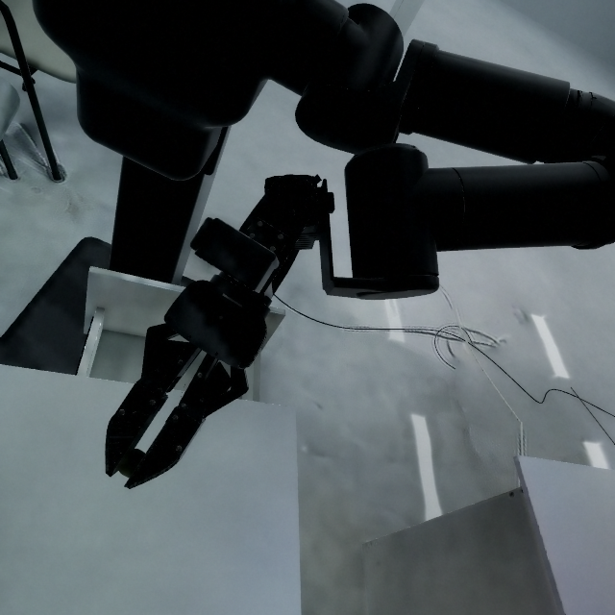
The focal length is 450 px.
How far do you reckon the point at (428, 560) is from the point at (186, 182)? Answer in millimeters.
1130 mm
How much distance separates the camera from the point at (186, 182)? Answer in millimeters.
827 mm
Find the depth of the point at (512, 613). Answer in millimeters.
947 mm
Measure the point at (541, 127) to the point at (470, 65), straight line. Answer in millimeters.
95 mm
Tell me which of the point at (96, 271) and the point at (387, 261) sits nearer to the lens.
the point at (387, 261)
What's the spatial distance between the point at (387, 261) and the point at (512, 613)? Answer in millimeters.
970 mm
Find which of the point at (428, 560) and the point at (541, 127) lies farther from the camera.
the point at (428, 560)
